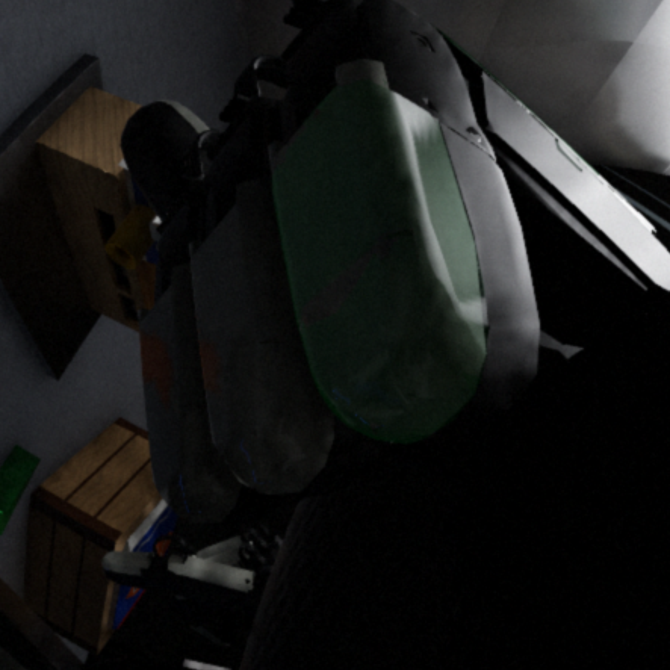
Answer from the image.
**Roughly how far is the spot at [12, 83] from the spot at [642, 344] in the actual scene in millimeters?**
298

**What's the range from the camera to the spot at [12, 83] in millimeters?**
267

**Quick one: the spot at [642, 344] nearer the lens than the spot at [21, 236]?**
Yes

